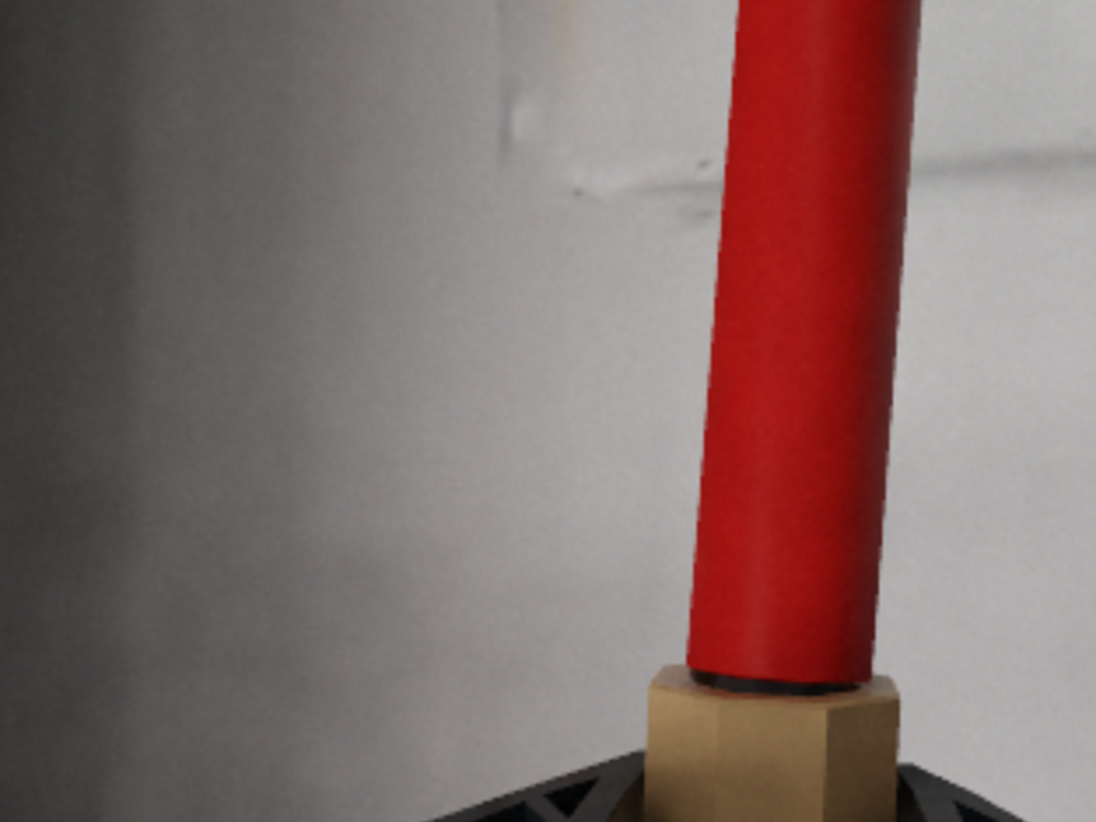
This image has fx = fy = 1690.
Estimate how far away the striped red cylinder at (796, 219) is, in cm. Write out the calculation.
True size ≈ 1.2 cm
Edge pixels: (721, 213), (906, 228)
Size in pixels = √((906 − 721)² + (228 − 213)²) = 186 px
Distance = focal length × true size / size in pixels = 1690 × 1.2 / 186 = 10.9 cm
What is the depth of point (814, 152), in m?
0.11
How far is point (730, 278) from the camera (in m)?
0.11
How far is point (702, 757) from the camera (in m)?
0.10
